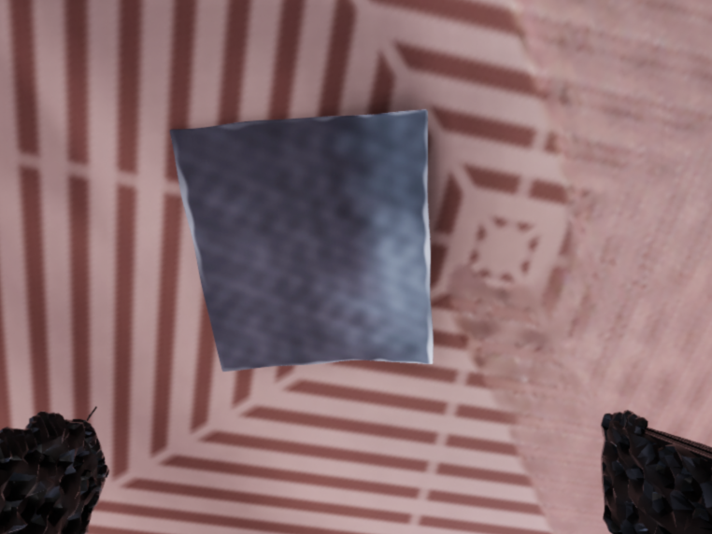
depth of the blue-grey square at pixel (356, 197)
Answer in centimeters.
=> 11.8 centimeters
What's the camera depth reading for point (417, 259) (centimeters)?
=> 12.1 centimeters
Less than 10 centimeters from the camera: is that where point (30, 523) is? (yes/no)
=> Yes
which is nearer, point (49, 415) or point (277, 272)
=> Point (49, 415)
How far are the blue-grey square at pixel (356, 197) and point (397, 192) from each other (centimeters)?
=> 1.2 centimeters
Point (48, 476) is it farther from camera than point (397, 192)? (yes/no)
=> No
I want to know how far point (234, 274) is from the camera. Answer in centimeters.
=> 12.6 centimeters
